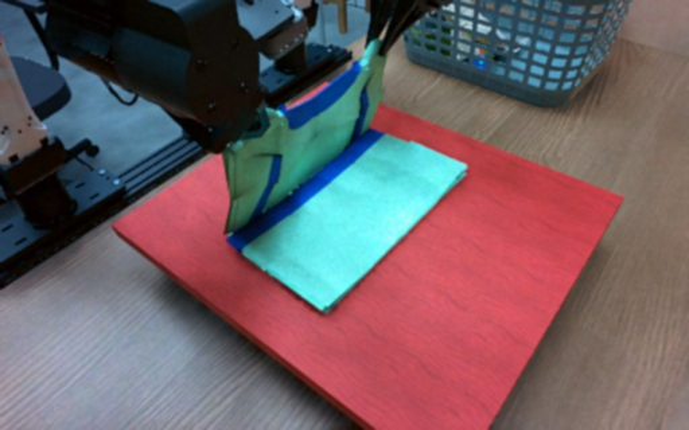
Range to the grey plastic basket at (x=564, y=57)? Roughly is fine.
0.80 m.
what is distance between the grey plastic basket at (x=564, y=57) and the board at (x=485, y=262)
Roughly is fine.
0.46 m.
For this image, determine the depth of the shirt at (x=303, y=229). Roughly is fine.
0.57 m.
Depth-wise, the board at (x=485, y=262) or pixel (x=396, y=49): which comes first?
The board at (x=485, y=262).
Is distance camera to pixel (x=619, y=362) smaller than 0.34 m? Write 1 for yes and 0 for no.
0
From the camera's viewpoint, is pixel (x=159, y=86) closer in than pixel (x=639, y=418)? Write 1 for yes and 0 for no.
1
